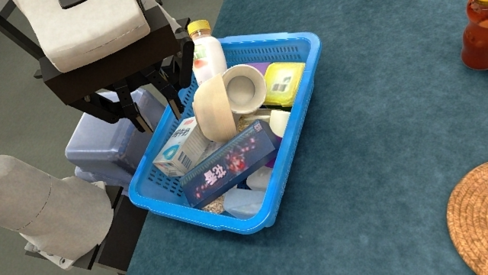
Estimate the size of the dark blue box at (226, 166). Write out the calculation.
Physical size ~ 17.3 cm
Edge pixels: (185, 196), (273, 133)
Apparent size = sqrt((273 - 185)**2 + (196 - 133)**2) = 108 px
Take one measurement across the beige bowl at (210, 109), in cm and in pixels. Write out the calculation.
Physical size ~ 10.0 cm
Edge pixels: (204, 81), (221, 142)
Apparent size = sqrt((221 - 204)**2 + (142 - 81)**2) = 63 px
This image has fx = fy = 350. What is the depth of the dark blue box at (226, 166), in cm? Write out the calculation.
Distance from the camera = focal length * physical size / apparent size = 350 * 17.3 / 108 = 56.1 cm
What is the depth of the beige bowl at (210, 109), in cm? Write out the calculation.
Distance from the camera = focal length * physical size / apparent size = 350 * 10.0 / 63 = 55.6 cm
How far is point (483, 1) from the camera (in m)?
0.45
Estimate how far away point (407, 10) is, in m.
0.66
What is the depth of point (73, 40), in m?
0.21
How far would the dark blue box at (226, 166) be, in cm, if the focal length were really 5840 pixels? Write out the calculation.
Distance from the camera = focal length * physical size / apparent size = 5840 * 17.3 / 108 = 935.5 cm
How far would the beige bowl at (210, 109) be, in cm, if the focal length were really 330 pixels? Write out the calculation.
Distance from the camera = focal length * physical size / apparent size = 330 * 10.0 / 63 = 52.4 cm
